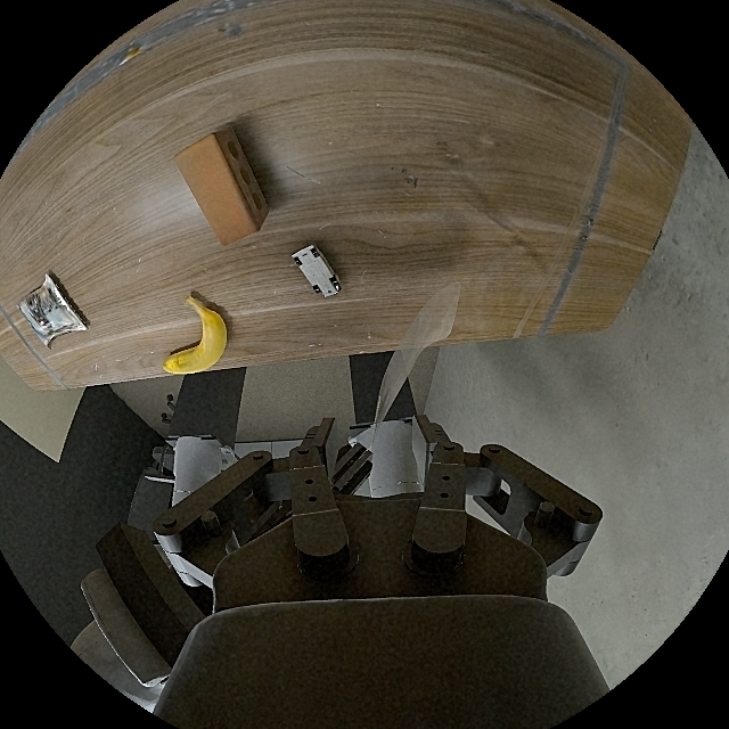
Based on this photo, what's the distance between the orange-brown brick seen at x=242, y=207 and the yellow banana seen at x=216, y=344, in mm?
Roughly 202 millimeters

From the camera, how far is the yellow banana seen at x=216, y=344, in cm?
Roughly 33.9 centimeters

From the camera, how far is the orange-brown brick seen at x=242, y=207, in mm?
Roughly 194 millimeters

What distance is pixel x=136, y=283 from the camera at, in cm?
Roughly 27.5 centimeters

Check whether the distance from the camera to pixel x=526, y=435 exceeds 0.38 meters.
Yes

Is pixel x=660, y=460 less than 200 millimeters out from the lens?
No

